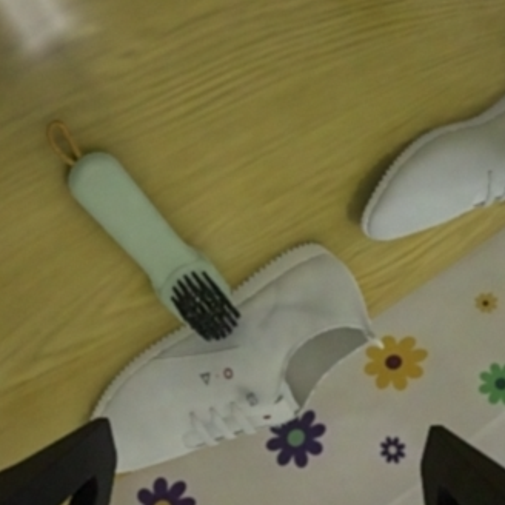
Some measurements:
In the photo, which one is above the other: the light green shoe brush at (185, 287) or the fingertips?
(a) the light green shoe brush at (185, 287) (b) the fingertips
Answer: a
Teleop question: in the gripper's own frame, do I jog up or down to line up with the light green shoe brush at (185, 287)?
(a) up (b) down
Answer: b
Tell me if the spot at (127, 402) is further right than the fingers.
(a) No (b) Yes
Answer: a
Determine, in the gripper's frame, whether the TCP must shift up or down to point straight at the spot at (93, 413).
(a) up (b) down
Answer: b
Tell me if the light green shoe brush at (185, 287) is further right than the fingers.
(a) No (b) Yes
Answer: a
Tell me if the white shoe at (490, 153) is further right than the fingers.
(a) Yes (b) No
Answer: a
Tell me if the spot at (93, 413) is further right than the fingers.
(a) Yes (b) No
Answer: b
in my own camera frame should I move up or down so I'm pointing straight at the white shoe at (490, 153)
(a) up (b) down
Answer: a
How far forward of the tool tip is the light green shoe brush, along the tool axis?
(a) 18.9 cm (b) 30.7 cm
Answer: a
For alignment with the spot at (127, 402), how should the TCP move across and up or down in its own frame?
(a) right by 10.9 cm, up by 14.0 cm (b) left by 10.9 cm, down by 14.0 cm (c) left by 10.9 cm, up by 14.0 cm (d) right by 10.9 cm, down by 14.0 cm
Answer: b
